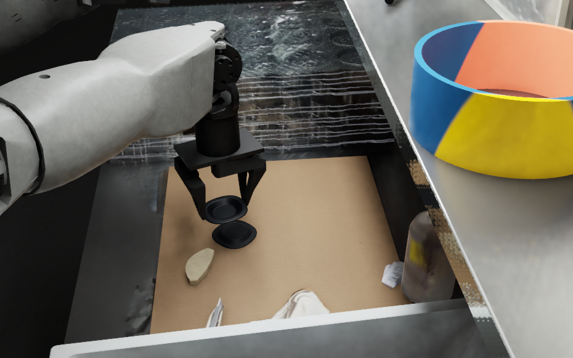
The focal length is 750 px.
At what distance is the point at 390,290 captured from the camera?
968mm

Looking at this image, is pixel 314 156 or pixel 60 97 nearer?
pixel 60 97

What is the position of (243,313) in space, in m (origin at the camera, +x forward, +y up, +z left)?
(0.935, -0.167, 0.053)

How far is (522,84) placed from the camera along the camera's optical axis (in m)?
0.595

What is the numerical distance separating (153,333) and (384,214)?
392 mm

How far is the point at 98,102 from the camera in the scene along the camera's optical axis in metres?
0.696

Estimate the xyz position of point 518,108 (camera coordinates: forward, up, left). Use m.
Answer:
(0.463, 0.044, -0.143)

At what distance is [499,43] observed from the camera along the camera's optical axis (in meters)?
0.583

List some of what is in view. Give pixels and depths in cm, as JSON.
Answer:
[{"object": "multicoloured tape roll", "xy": [474, 127], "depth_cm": 48.2}, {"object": "rounded disc", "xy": [228, 204], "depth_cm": 104.7}, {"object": "beige block", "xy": [204, 264], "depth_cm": 100.1}]

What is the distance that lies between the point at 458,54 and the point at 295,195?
1.981ft

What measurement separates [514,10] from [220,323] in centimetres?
48.8

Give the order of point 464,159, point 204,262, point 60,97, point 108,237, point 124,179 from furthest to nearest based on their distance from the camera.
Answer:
point 124,179, point 108,237, point 204,262, point 60,97, point 464,159

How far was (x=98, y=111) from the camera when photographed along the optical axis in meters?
0.694

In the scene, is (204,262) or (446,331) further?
(204,262)

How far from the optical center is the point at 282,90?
1.229 metres

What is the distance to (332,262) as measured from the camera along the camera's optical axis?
1018mm

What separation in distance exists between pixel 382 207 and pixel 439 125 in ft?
2.075

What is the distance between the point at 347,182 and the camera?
3.899ft
